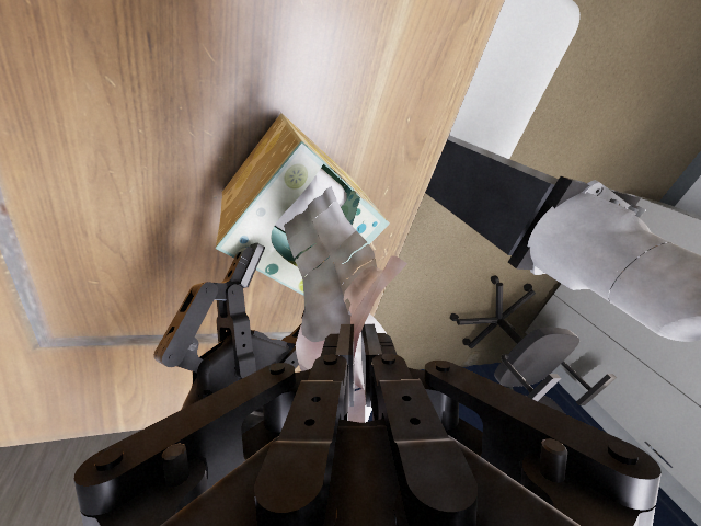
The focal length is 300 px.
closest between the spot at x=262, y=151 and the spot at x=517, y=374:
The spot at x=262, y=151.
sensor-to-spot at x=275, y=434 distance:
102mm.
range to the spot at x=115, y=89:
273mm.
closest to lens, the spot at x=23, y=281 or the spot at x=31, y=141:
The spot at x=31, y=141.
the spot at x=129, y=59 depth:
265mm.
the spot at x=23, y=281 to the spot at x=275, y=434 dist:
413mm.
